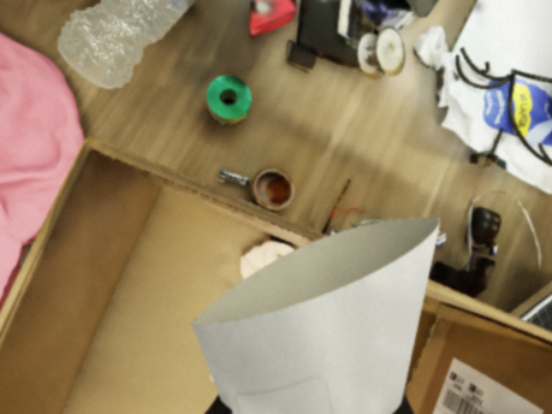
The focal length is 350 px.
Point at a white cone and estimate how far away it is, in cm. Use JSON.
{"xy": [297, 354], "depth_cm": 9.4}
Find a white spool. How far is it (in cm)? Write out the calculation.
Location: (386, 51)
Edges: (358, 59), (403, 47)
Size in the image = √((403 − 358)² + (59 − 47)²) = 47 px
Real size ≈ 6.4 cm
Distance from the camera = focal length × real size ÷ size in the image = 350 × 6.4 ÷ 47 = 47.7 cm
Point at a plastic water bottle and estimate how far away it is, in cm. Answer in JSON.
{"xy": [135, 12], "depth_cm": 34.6}
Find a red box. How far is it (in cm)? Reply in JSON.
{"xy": [262, 10], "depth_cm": 41.4}
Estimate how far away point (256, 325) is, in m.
0.095
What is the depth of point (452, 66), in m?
0.512
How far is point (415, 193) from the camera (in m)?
0.516
